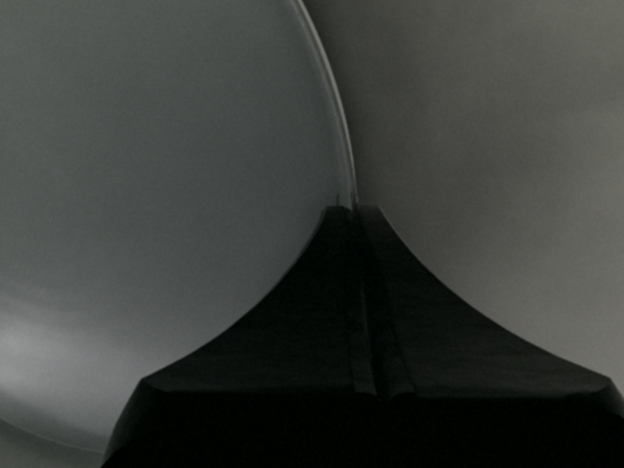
Query: How far away does the point at x=30, y=41 sit from the point where this was shot? Tell me briefly.
Result: Looks like 15.1 centimeters.
Query: quick q: the point at x=11, y=359 farther from cam than the point at x=582, y=462? Return a boolean.
Result: true
Query: What's the distance to the point at x=317, y=318 from the camera position? Tell me briefly.
Result: Approximately 8.0 centimeters.
Query: The point at x=450, y=137 or the point at x=50, y=336, which one's closer? Answer in a sentence.
Result: It looks like the point at x=450, y=137 is nearer.
Query: How far back from the lens is the point at x=514, y=163? Tell me briefly.
Result: 14.9 centimeters from the camera.
Query: Based on this photo, what's the distance between the point at x=450, y=137 and the point at x=317, y=318? Tell me briefly.
Result: About 8.4 centimeters.
